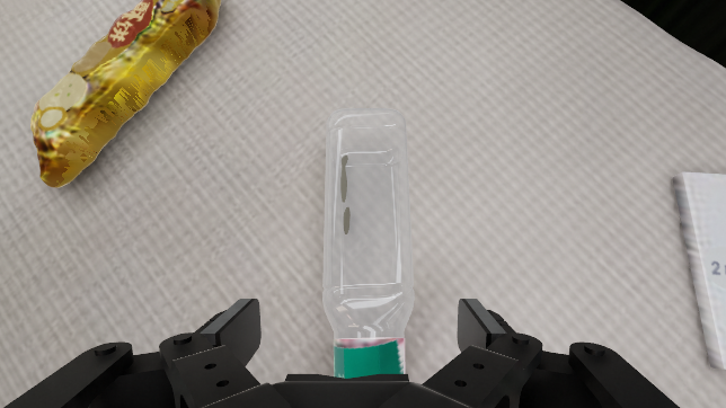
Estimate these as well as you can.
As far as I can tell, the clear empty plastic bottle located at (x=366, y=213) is 20.8 centimetres from the camera.
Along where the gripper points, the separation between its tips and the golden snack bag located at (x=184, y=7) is 16.2 centimetres.
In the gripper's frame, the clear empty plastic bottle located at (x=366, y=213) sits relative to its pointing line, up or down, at 4.0 centimetres up.
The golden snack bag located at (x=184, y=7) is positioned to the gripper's left.
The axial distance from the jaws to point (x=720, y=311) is 7.8 centimetres.
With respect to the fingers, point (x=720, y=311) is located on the right.
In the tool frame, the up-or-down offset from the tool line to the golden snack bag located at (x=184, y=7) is 20.0 centimetres up.
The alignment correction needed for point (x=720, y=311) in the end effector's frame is 24.4 centimetres right and 2.9 centimetres down.
